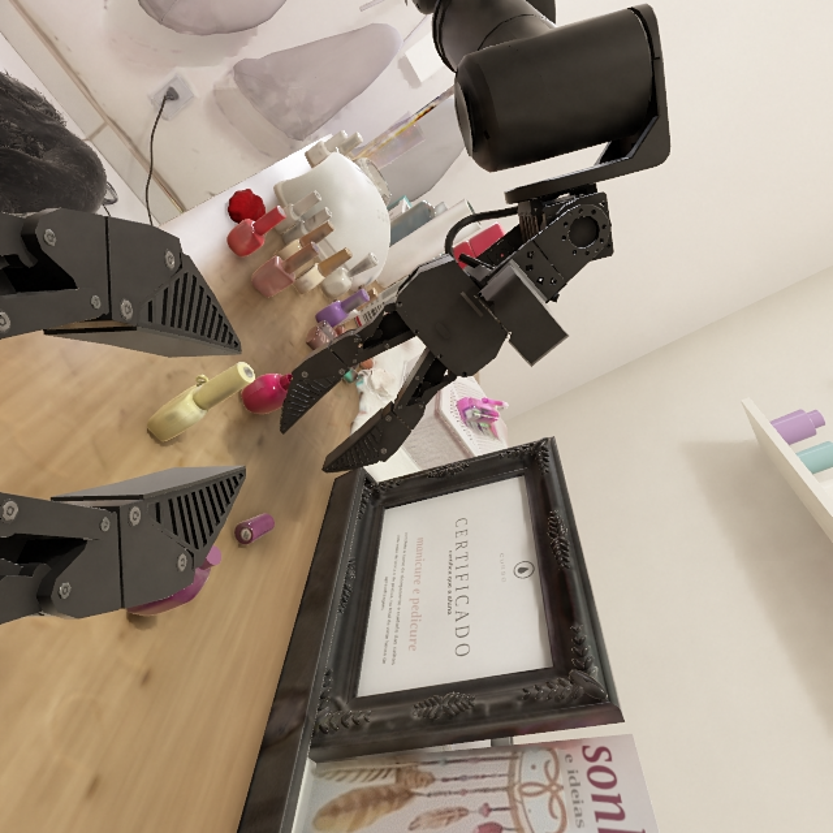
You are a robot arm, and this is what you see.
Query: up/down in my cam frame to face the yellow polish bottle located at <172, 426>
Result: down
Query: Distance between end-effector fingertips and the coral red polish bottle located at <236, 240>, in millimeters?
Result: 444
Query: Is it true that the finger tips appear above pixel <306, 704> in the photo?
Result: yes
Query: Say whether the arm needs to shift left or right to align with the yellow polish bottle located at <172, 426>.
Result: left
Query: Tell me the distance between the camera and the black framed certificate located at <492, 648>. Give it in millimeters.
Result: 378
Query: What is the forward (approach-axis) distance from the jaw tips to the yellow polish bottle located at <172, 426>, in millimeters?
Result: 176
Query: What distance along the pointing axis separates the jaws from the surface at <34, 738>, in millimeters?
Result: 44
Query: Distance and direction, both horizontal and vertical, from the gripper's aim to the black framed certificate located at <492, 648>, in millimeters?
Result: 115 to the right, 162 down
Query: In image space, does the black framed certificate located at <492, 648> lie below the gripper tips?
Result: yes
